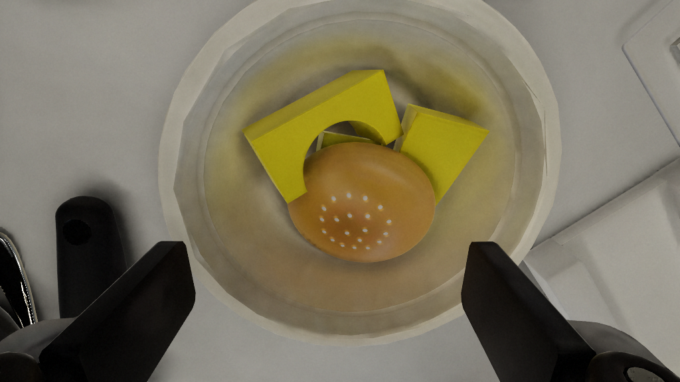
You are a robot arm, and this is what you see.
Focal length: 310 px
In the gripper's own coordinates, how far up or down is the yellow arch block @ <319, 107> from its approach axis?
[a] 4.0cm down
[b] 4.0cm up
b
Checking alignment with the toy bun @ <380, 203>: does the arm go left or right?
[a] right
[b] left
a
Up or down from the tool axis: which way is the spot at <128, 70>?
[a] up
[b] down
a
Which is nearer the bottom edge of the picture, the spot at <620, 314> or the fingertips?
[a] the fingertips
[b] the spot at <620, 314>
b
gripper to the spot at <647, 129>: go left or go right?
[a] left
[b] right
b
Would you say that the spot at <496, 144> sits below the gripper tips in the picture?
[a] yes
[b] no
b
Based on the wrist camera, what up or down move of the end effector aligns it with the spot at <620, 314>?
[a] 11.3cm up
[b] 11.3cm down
b
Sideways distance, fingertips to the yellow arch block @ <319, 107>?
0.4cm to the left
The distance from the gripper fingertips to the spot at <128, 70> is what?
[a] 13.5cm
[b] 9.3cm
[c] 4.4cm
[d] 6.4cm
a
